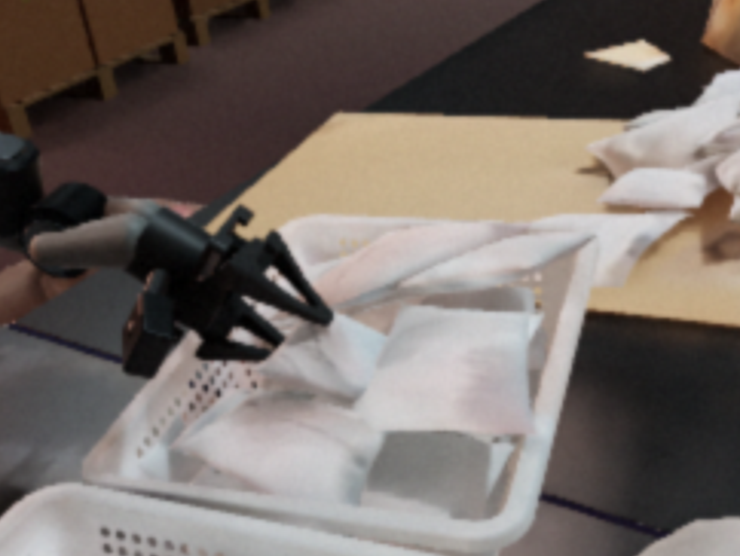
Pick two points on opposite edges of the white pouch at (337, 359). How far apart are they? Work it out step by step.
Real size: about 6.7 cm
Edges: (284, 339), (372, 372)
Size in the image = sqrt((372 - 284)^2 + (372 - 339)^2) = 94 px
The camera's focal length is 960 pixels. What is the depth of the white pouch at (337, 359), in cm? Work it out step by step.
Distance = focal length * real size / size in the image = 960 * 6.7 / 94 = 68.4 cm
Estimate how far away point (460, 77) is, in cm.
162.5
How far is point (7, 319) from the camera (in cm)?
132.0
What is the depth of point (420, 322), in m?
0.717
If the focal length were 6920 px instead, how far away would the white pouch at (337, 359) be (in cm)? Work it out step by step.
Distance = focal length * real size / size in the image = 6920 * 6.7 / 94 = 493.2 cm
